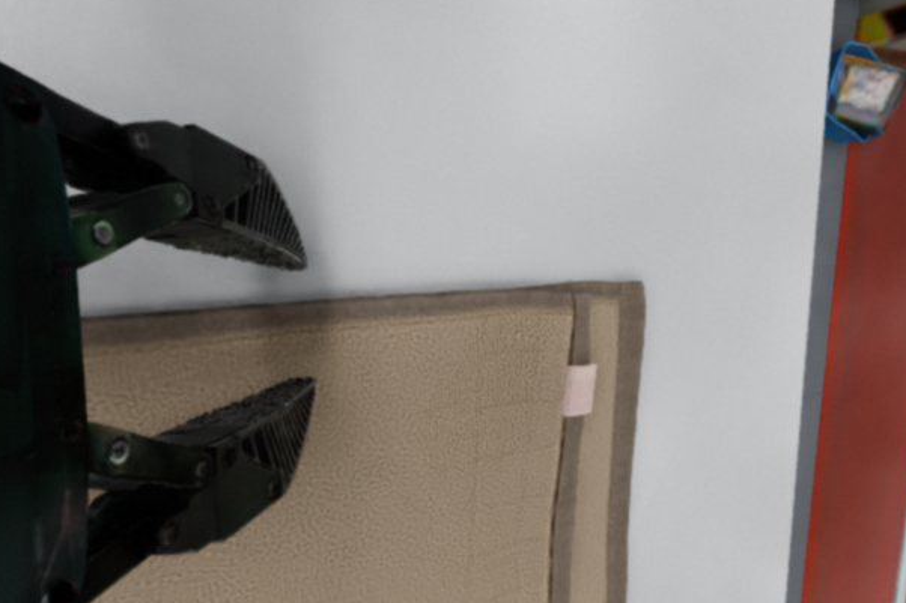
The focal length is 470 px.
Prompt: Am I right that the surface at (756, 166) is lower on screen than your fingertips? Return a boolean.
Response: False.

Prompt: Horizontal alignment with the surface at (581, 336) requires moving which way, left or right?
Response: Right.

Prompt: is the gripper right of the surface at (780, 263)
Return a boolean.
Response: False

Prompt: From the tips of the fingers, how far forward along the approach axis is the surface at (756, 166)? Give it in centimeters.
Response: 14.0 cm.

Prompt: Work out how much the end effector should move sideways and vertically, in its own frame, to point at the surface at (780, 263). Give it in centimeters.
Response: Right by 27.6 cm and up by 3.6 cm.

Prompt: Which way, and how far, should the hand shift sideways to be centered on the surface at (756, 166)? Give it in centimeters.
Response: Right by 24.6 cm.

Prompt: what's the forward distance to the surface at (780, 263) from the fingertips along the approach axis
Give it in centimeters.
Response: 17.0 cm.

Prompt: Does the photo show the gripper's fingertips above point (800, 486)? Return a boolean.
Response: True.

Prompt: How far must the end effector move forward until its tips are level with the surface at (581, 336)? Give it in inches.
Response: 3.1 in.

